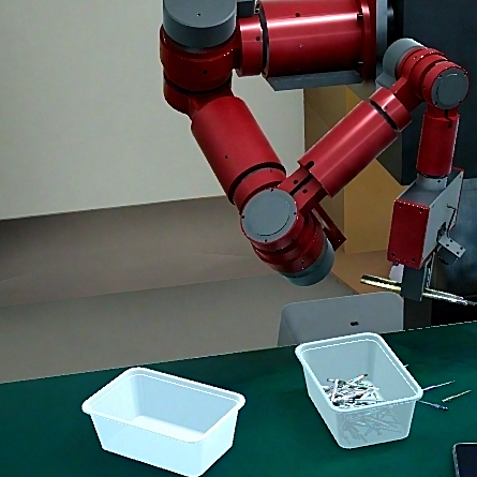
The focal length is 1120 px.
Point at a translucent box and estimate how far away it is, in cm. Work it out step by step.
Position in the image: (355, 425)
Edge pixels: (314, 403), (408, 373)
Apparent span = sqrt((408 - 314)^2 + (403 - 373)^2) = 99 px
True span: about 12.8 cm
Depth = focal length * true span / apparent span = 1120 * 12.8 / 99 = 144.8 cm
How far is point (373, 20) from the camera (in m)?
1.497
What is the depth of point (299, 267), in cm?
143.2
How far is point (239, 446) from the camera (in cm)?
136.2
